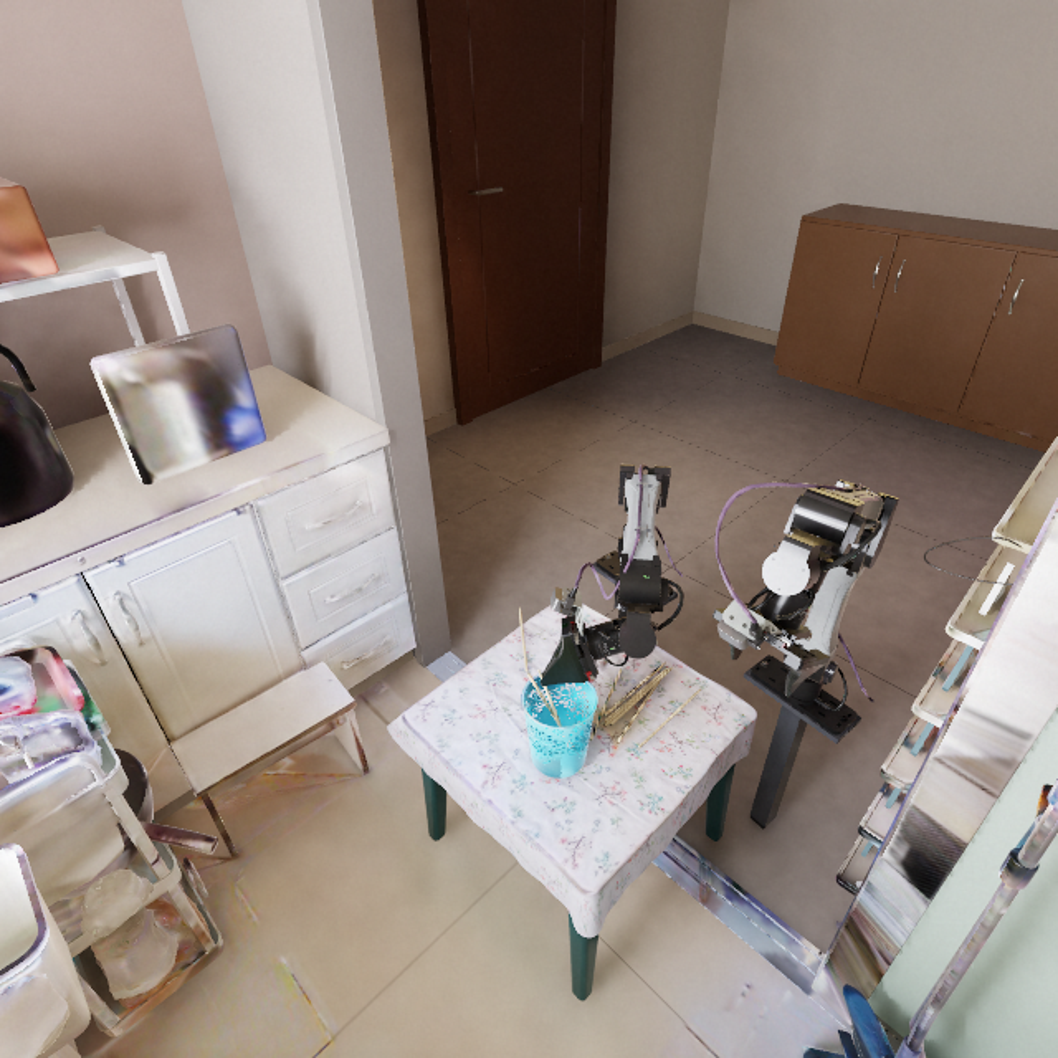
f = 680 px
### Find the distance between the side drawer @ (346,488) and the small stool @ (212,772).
0.66 metres

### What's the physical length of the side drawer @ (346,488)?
0.31 metres

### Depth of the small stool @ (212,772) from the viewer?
1.42 metres

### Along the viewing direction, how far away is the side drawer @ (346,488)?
1.55 metres

